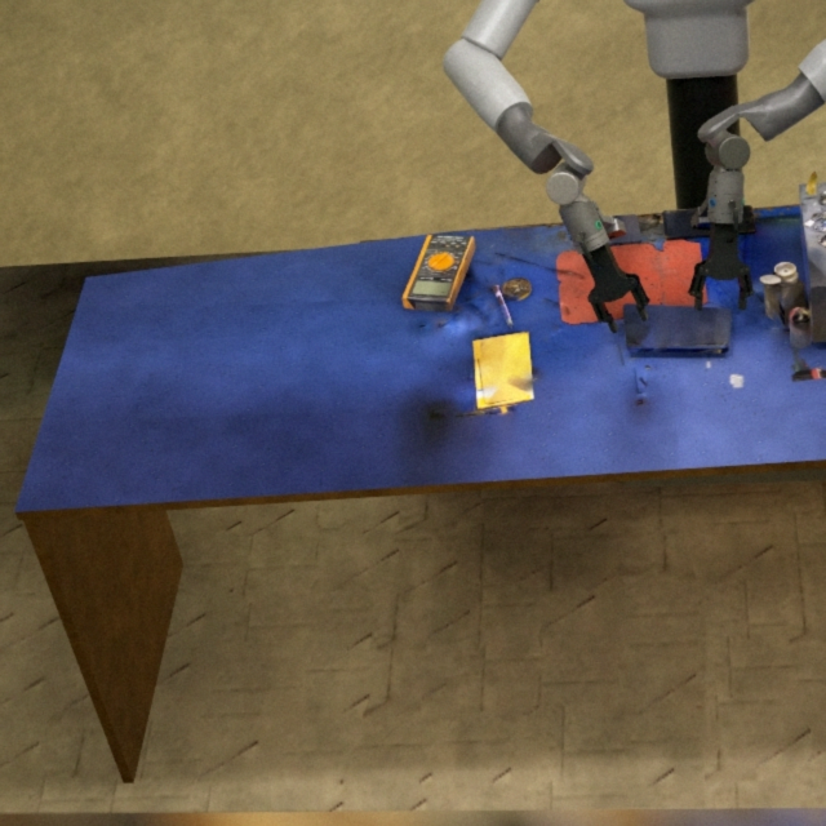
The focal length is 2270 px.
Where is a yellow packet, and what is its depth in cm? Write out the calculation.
Pixel: (507, 352)
Endpoints: (474, 372), (531, 368)
Size in pixels = sqrt((531 - 474)^2 + (372 - 368)^2) = 57 px
Physical size: about 9.7 cm
Depth = focal length * physical size / size in pixels = 2270 * 9.7 / 57 = 386.3 cm
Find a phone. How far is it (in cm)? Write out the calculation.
Pixel: (671, 323)
Endpoints: (624, 327), (730, 329)
Size in pixels = sqrt((730 - 624)^2 + (329 - 327)^2) = 106 px
Physical size: about 17.8 cm
Depth = focal length * physical size / size in pixels = 2270 * 17.8 / 106 = 381.2 cm
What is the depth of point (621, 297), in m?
3.796
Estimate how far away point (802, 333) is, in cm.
377.1
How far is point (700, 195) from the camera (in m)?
4.276
